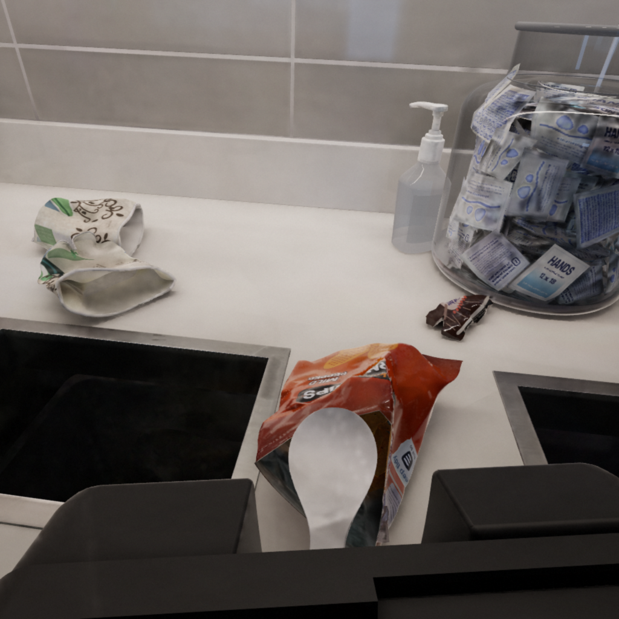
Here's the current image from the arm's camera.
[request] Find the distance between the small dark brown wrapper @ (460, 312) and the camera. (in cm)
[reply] Depth: 43.1 cm.
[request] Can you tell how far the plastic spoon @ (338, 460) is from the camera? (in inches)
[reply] I'd estimate 7.2 in.
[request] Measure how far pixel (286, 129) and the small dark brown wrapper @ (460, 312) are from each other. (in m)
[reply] Just about 0.391 m.
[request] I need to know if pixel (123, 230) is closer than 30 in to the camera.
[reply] Yes.
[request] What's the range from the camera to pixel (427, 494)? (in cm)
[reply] About 28.5 cm from the camera.
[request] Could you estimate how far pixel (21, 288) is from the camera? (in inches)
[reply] Its depth is about 18.5 in.
